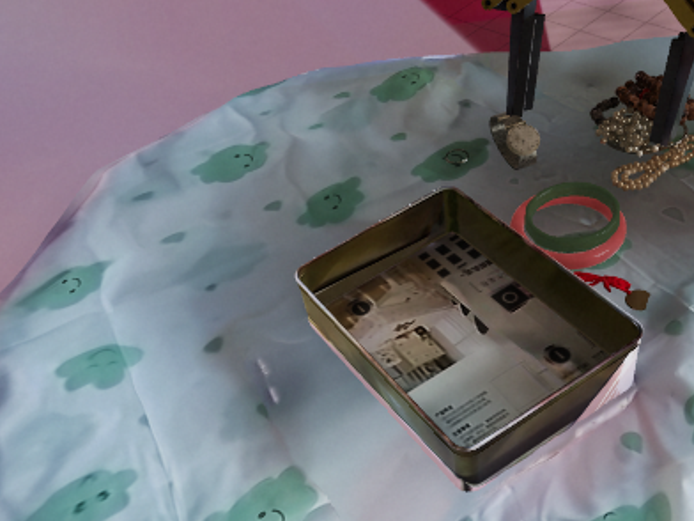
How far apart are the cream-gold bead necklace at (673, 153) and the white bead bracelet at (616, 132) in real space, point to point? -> Approx. 49 mm
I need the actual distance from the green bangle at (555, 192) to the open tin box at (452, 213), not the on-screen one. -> Approx. 81 mm
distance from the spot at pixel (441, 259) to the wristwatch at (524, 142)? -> Approx. 125 mm
